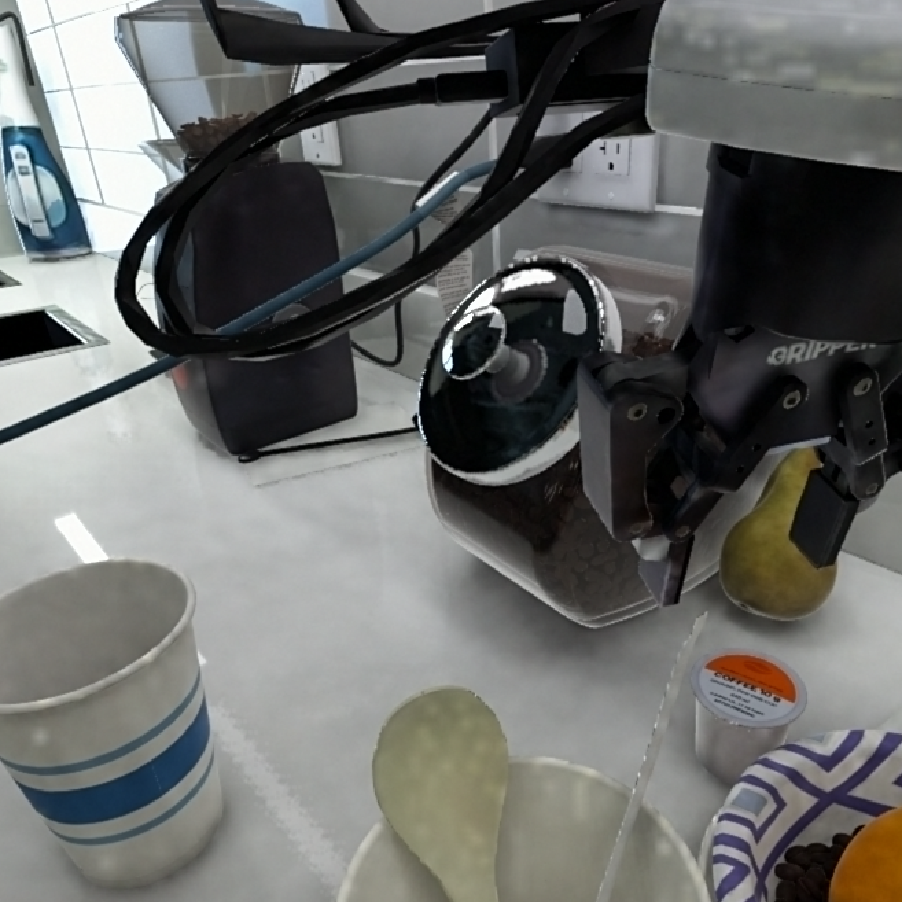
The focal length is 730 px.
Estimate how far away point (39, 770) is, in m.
0.253
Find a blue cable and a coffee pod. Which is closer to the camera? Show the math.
Blue cable: pixel (143, 375), depth ≈ 45.7 cm
Coffee pod: pixel (743, 703), depth ≈ 31.6 cm
Comparison: 31.6 < 45.7
Closer: coffee pod
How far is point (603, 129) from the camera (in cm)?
18.0
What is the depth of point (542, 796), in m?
0.211
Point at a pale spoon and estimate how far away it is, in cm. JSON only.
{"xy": [415, 783], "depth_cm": 19.7}
